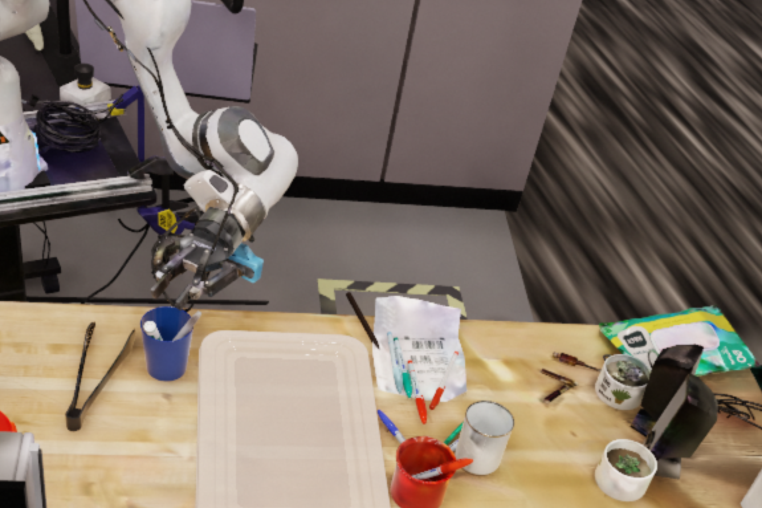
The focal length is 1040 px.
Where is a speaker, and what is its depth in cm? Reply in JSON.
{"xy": [675, 444], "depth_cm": 158.1}
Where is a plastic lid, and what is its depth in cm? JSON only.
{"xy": [278, 456], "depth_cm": 155.1}
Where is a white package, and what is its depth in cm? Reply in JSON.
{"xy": [435, 326], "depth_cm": 180.3}
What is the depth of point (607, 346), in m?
1.846
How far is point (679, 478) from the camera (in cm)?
163.0
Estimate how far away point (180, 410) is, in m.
1.606
